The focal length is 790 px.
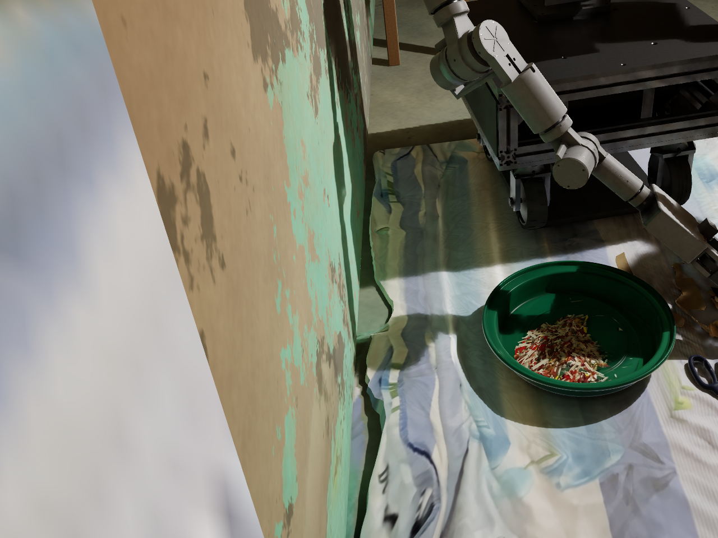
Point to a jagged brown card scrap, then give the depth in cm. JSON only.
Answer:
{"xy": [696, 302], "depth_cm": 152.8}

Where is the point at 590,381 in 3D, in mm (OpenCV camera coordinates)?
(421, 206, 1431)

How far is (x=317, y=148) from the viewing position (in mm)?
1240

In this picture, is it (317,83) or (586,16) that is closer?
(317,83)

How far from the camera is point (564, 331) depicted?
5.022ft

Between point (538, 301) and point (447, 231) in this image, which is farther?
point (447, 231)

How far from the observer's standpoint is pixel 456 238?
1850mm

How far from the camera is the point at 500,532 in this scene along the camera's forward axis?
1.218m

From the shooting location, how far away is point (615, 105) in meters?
1.794

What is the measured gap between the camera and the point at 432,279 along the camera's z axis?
172.4cm

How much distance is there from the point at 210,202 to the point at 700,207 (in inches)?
60.02

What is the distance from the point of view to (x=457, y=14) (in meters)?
1.411

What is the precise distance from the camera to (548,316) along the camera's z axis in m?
1.589

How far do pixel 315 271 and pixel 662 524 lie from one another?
0.653 meters

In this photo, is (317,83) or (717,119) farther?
(717,119)

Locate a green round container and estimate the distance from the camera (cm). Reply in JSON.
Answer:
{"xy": [502, 317], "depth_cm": 159.0}

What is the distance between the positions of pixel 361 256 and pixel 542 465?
2.323 feet

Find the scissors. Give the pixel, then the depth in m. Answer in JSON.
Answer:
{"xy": [712, 387], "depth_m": 1.384}

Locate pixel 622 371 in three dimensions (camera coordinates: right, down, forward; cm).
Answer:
(48.6, 18.9, 145.0)

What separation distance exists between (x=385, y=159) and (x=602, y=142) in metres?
0.696
